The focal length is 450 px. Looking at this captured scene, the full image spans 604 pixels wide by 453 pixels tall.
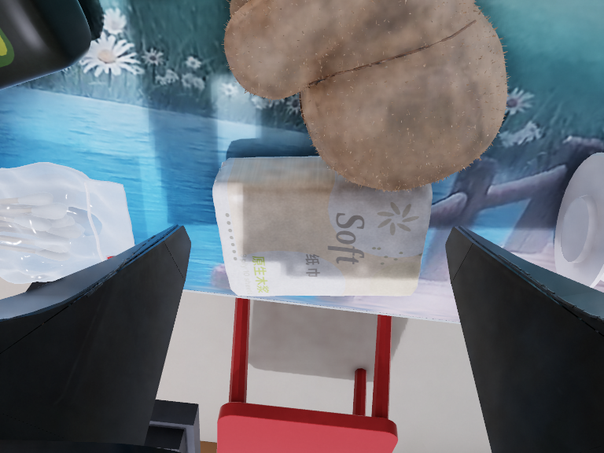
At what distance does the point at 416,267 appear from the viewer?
0.149 metres

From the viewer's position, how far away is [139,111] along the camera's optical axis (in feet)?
0.463

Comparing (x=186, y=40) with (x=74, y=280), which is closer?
(x=74, y=280)

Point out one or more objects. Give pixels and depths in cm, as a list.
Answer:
- tan bear [432, 78]: 8.9 cm
- small red stool [266, 429]: 74.4 cm

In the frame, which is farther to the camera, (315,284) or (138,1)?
(315,284)

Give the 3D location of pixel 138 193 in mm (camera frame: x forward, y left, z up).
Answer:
(161, 58, 12)

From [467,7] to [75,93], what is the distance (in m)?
0.113

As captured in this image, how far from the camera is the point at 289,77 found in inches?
3.59

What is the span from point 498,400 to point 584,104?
8.8 centimetres

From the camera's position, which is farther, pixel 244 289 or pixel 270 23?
pixel 244 289

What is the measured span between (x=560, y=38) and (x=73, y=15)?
12.8 cm

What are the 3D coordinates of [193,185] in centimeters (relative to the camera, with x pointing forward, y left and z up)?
(15.8, 3.8, 1.4)

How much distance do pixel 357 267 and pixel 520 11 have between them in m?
0.086

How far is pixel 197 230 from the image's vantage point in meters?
0.170

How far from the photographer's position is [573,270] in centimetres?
15.1

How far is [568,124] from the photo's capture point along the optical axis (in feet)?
0.450

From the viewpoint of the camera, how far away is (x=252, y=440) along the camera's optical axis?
76.9 cm

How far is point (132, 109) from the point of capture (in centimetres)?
14.1
